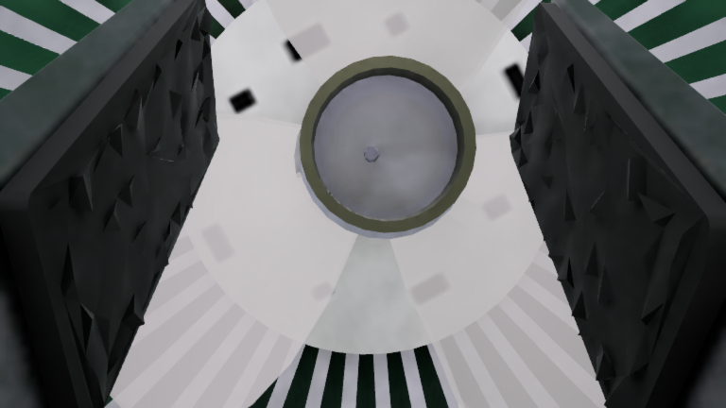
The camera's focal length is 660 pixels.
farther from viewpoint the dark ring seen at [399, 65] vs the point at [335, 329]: The point at [335, 329].
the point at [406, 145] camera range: 4 inches.
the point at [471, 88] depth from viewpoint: 6 inches.
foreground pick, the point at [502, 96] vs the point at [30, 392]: The point at [30, 392].
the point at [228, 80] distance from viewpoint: 6 inches.
